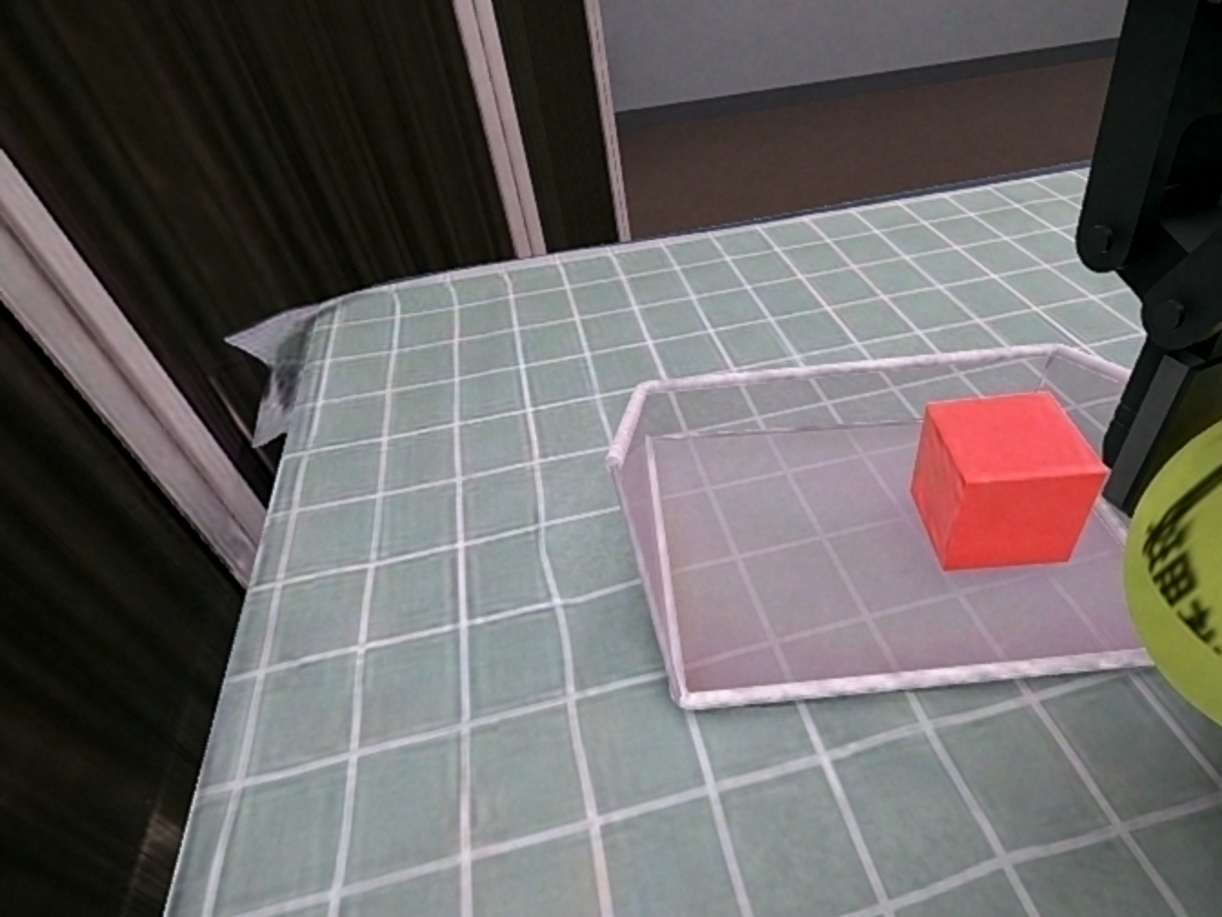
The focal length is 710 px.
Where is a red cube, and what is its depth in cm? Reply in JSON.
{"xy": [1024, 490], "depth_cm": 25.3}
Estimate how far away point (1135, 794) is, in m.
0.218
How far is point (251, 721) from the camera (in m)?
0.259
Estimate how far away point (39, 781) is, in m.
0.474
